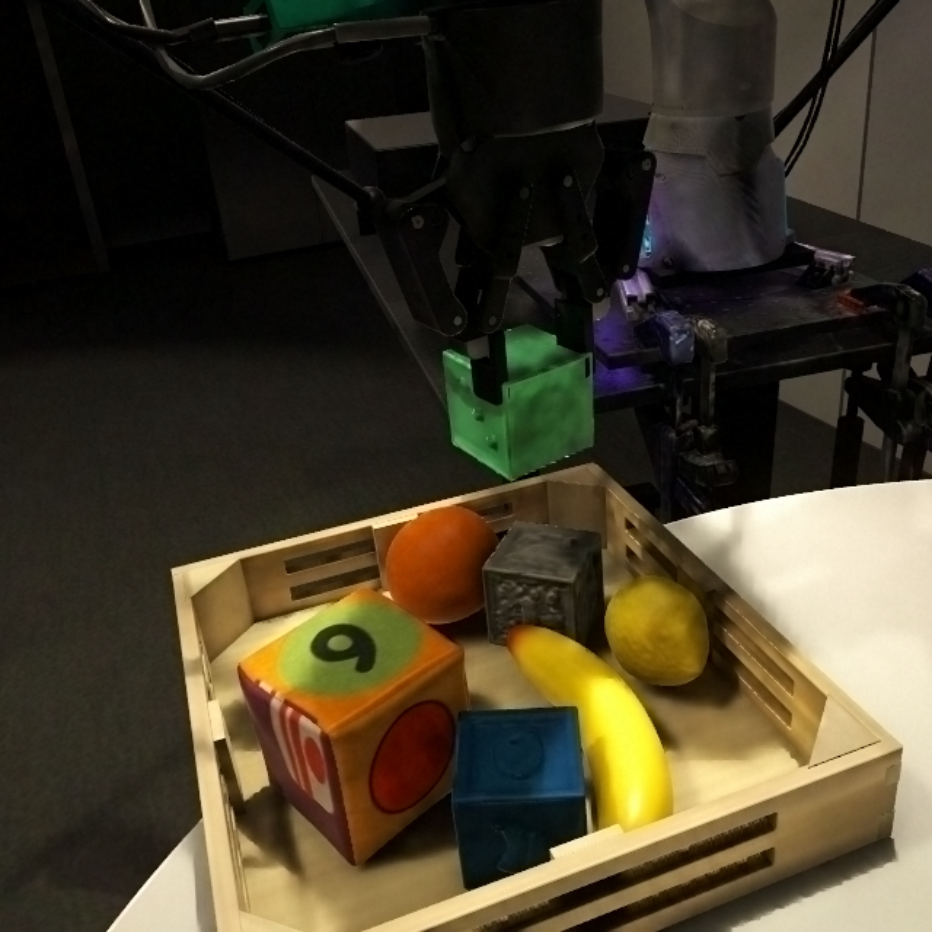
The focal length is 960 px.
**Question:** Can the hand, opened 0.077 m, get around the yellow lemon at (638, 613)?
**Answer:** Yes

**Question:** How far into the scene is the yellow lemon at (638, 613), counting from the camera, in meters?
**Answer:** About 0.496 m

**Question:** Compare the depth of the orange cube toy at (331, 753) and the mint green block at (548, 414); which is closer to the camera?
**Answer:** The orange cube toy

